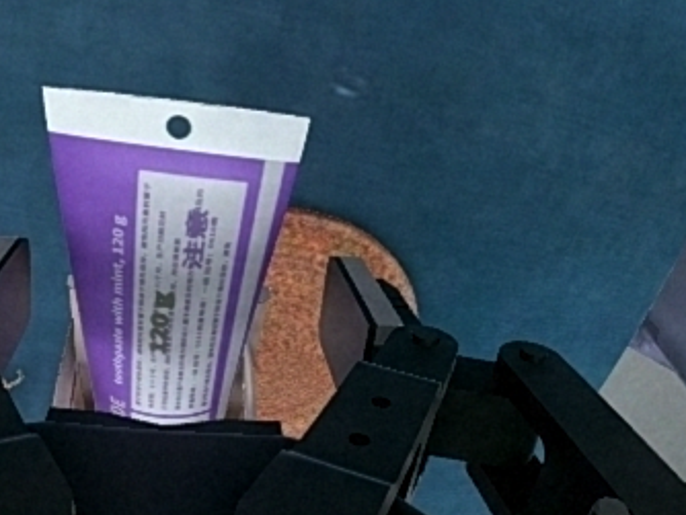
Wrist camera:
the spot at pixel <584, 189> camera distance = 317 millimeters
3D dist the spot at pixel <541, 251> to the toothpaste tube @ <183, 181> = 247 millimeters
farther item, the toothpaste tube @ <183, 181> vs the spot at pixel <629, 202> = The spot at pixel <629, 202>
